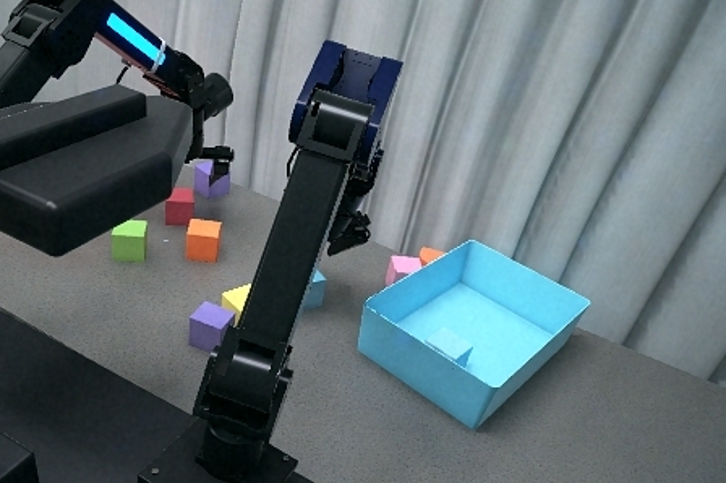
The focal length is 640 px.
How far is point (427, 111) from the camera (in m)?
1.175
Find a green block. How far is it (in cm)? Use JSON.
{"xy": [127, 240], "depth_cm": 113.5}
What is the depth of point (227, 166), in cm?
119.4
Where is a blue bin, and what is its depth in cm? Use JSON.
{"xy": [499, 308], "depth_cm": 120.8}
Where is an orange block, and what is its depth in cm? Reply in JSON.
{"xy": [201, 247], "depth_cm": 117.8}
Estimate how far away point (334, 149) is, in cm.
61.5
